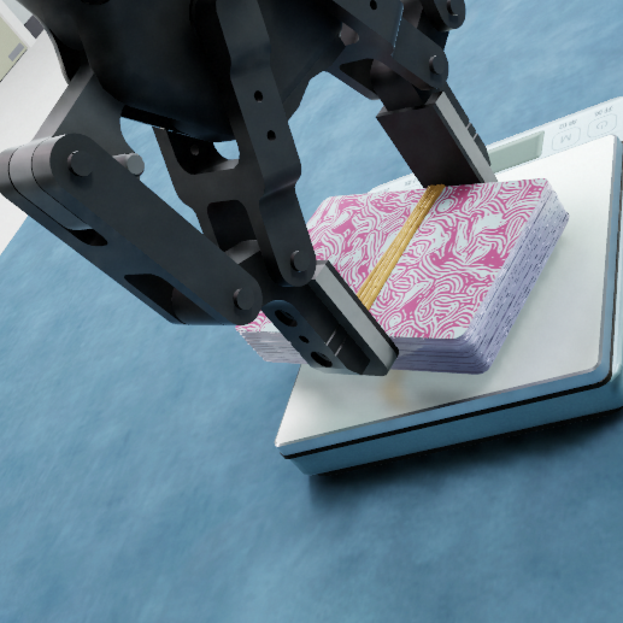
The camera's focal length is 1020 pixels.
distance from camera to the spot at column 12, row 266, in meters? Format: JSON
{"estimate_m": 0.592}
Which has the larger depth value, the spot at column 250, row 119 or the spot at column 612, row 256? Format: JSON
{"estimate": "spot at column 612, row 256"}
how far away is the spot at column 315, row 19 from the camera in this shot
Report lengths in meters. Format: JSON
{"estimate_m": 0.248}
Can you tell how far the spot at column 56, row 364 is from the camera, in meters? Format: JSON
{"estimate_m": 0.466}
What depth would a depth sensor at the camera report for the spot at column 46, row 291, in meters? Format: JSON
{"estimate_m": 0.536}
